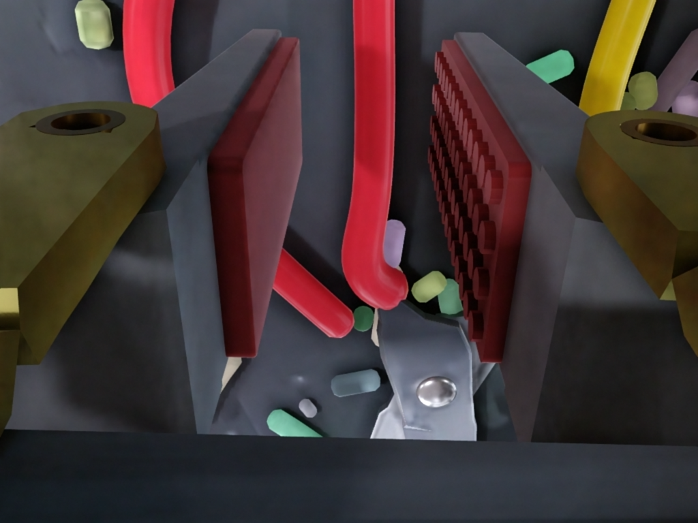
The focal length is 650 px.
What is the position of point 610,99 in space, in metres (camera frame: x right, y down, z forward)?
(0.054, -0.033, 0.134)

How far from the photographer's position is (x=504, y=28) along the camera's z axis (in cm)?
14.2

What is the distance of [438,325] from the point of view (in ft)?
0.551

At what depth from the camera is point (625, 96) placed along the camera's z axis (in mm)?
144

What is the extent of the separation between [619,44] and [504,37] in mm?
24

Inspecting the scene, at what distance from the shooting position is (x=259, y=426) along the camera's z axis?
7.88 inches

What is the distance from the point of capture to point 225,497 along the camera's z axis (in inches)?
0.94

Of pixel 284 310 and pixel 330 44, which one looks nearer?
pixel 330 44

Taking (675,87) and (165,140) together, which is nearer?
(165,140)

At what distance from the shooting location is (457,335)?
16.9cm

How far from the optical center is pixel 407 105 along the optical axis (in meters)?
0.150

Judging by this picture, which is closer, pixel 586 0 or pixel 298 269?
pixel 586 0

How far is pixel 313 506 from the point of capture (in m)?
0.024

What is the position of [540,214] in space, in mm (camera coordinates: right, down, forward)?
(15, -4, 52)

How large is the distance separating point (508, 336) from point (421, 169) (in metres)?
0.100

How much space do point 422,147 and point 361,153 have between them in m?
0.021
